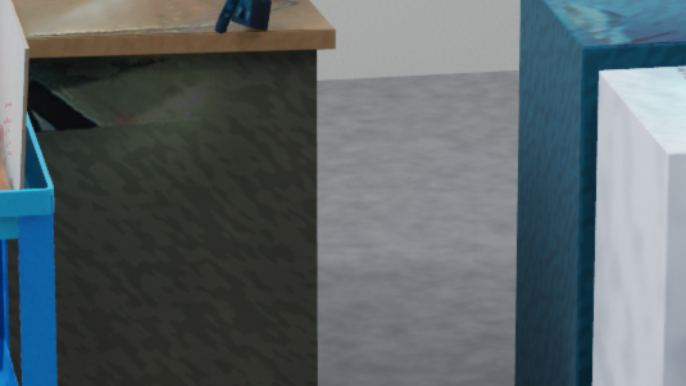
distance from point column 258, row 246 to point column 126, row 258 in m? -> 0.18
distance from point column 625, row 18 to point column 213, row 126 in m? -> 0.58
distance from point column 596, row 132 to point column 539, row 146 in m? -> 0.26
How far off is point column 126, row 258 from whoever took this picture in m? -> 5.40
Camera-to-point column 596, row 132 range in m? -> 5.40
